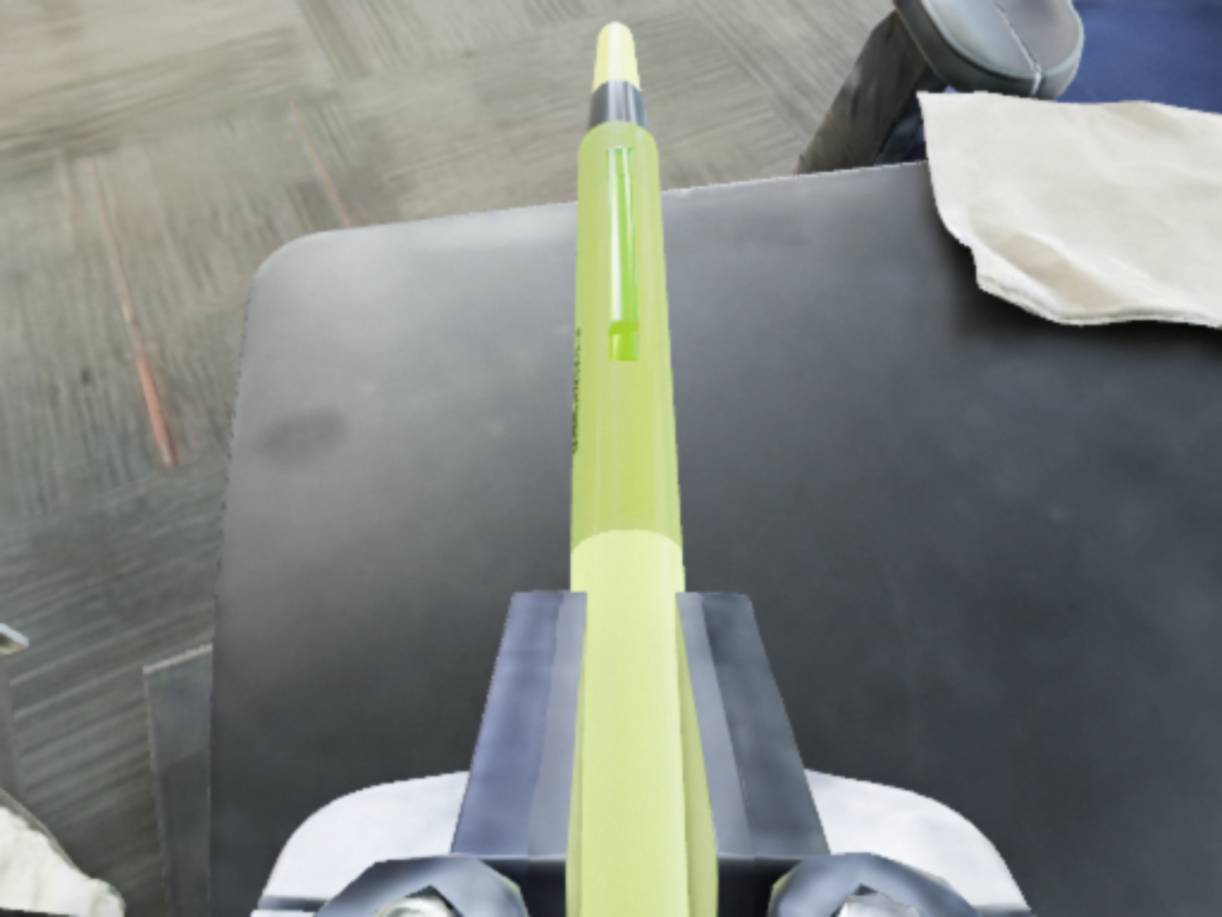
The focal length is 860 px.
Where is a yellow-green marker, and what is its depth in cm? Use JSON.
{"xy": [621, 330], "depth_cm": 10.5}
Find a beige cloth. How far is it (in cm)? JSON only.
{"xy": [1120, 192], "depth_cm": 29.3}
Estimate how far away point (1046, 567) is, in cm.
22.9
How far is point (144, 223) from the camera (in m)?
1.246
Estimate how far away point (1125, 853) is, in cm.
19.3
